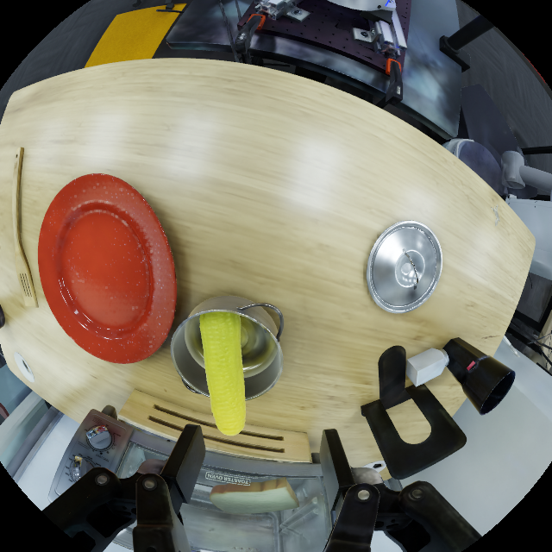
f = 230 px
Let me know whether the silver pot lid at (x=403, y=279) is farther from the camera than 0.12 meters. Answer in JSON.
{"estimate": true}
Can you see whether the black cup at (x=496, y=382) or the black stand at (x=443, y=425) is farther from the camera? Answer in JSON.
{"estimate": "black stand"}
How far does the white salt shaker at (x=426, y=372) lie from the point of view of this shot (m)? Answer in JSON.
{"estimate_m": 0.268}
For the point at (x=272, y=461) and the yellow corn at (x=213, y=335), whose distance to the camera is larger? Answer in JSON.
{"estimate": "point at (x=272, y=461)"}
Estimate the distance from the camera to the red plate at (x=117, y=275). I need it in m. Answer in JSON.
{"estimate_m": 0.247}
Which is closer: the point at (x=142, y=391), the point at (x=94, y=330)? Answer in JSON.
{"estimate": "point at (x=94, y=330)"}
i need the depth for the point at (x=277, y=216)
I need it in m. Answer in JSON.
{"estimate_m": 0.240}
